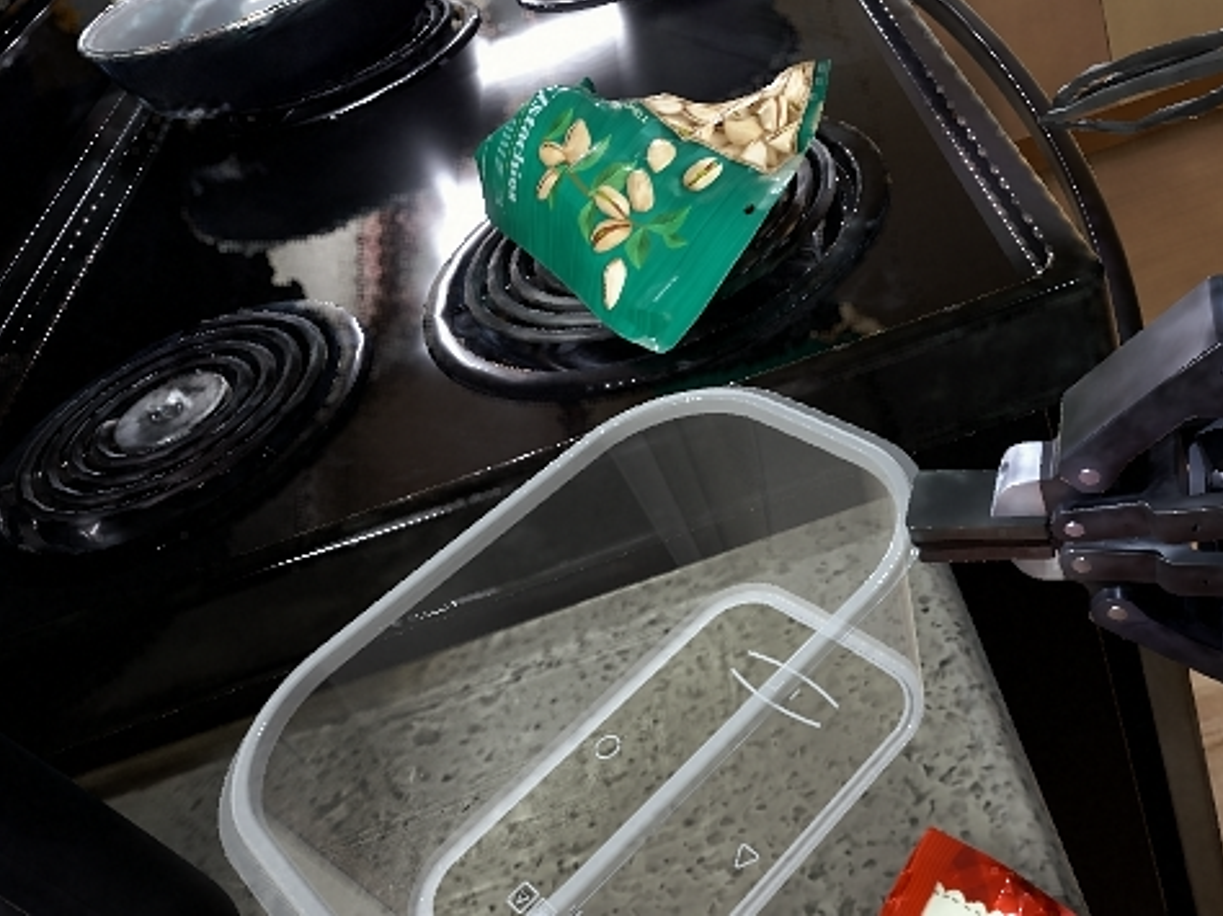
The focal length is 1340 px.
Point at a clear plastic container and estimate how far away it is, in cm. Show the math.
Position in the image: (401, 798)
Opposite edges: (315, 651), (918, 651)
Apparent size = 918 - 315 = 603 px
Actual size ≈ 17.2 cm
Depth = focal length · actual size / apparent size = 1340 · 17.2 / 603 = 38.2 cm
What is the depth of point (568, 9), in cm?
95.8
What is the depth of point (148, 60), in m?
0.89
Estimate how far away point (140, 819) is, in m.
0.50
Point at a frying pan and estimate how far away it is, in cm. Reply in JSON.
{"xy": [267, 70], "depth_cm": 90.0}
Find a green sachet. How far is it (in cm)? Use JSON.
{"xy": [576, 179], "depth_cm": 59.7}
